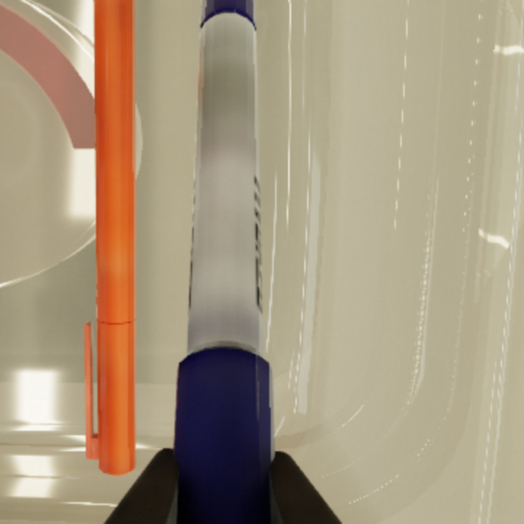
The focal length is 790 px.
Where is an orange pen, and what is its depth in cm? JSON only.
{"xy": [121, 41], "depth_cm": 18.0}
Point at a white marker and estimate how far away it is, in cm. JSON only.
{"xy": [220, 137], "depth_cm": 13.6}
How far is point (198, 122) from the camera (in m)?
0.143
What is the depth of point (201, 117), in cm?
14.2
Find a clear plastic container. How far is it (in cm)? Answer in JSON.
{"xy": [21, 221], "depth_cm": 19.4}
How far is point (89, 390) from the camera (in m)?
0.199
